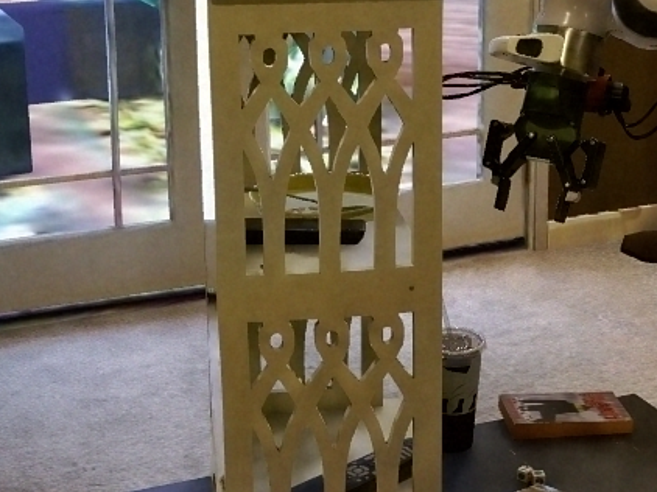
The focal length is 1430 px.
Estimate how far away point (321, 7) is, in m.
1.406
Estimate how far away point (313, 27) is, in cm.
140.9
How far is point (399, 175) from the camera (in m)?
1.459
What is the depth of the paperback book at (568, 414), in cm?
207.1
